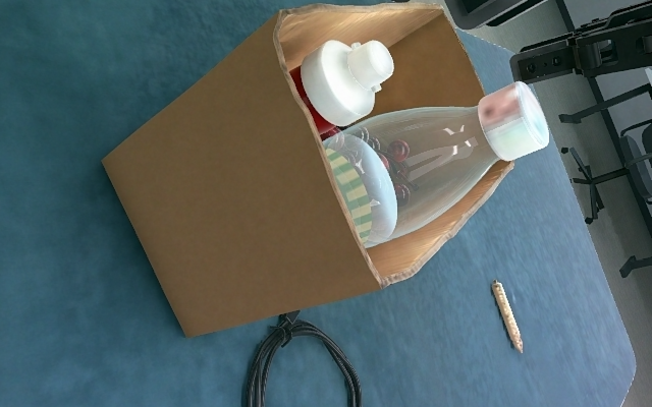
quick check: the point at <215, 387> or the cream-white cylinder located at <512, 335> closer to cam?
the point at <215, 387>
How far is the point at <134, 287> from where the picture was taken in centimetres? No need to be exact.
Its depth is about 32 centimetres.
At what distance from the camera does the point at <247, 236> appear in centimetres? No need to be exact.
It's 27 centimetres away.
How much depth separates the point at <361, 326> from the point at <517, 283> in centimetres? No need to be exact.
Around 29 centimetres deeper.
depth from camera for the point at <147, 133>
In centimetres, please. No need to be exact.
Around 30 centimetres.
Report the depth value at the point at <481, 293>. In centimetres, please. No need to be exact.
Depth: 66 centimetres.
